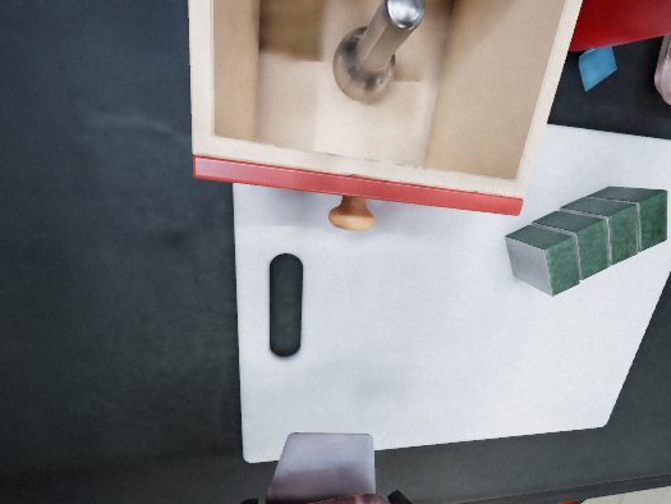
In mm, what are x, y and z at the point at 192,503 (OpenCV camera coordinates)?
(-120, 215, 252)

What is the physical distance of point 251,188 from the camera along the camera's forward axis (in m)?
0.179

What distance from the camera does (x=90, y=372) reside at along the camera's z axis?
0.686 feet

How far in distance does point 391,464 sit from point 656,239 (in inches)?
10.97

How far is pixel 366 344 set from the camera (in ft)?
0.717

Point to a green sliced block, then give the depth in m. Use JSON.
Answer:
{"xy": [554, 262], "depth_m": 0.172}

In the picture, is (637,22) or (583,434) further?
(583,434)

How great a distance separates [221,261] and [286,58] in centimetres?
12.5

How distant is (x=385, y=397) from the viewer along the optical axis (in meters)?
0.235

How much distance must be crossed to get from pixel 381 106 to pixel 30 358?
0.896 feet

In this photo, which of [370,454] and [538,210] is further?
[538,210]

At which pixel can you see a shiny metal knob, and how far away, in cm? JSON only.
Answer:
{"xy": [398, 18], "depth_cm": 9.5}

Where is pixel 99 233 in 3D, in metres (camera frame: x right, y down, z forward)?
(-0.140, -0.010, 0.185)

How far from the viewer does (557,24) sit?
0.087 metres

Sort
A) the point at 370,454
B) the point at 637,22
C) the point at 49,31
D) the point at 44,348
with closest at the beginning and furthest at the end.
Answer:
the point at 370,454 < the point at 637,22 < the point at 49,31 < the point at 44,348

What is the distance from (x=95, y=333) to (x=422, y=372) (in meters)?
0.236

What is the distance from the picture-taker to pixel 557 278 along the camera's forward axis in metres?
0.176

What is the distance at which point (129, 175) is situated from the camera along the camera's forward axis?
178 mm

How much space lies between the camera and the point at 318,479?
8.4cm
